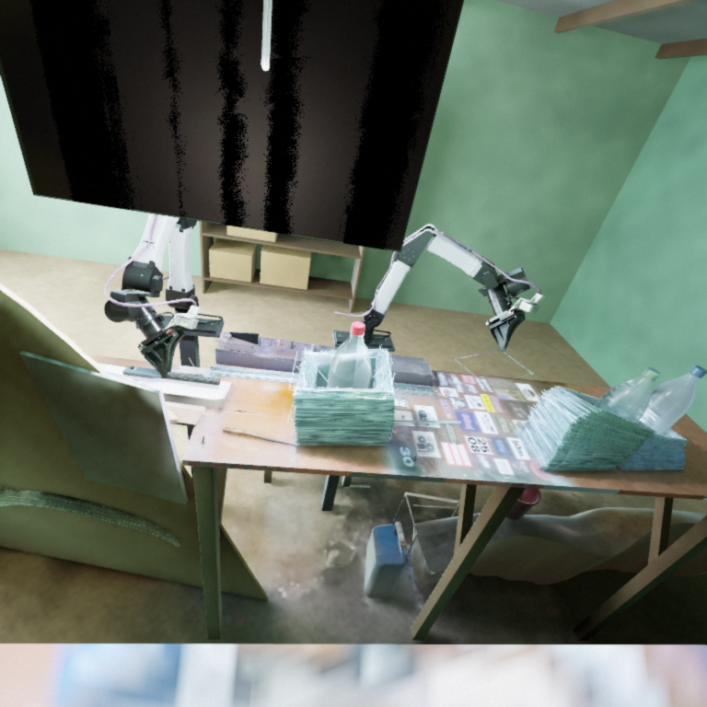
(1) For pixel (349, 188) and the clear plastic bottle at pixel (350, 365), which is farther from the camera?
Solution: the clear plastic bottle at pixel (350, 365)
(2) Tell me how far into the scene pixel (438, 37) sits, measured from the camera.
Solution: approx. 469 millimeters
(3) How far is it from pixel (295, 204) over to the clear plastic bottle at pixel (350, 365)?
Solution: approx. 388 millimeters
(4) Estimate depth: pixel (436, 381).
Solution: approx. 1297 millimeters
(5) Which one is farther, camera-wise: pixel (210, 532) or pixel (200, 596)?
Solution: pixel (200, 596)
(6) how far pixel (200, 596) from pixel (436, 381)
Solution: approx. 1310 millimeters
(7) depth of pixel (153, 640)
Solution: approx. 1427 millimeters
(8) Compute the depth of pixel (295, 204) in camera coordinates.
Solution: approx. 577 millimeters
